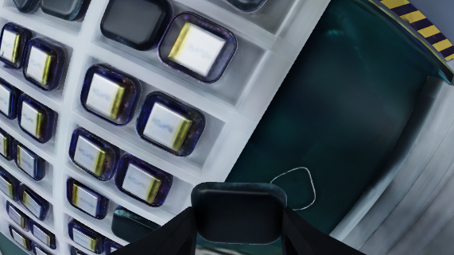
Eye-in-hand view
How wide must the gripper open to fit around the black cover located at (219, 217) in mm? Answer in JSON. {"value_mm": 42}
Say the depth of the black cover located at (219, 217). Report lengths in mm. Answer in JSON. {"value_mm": 109}
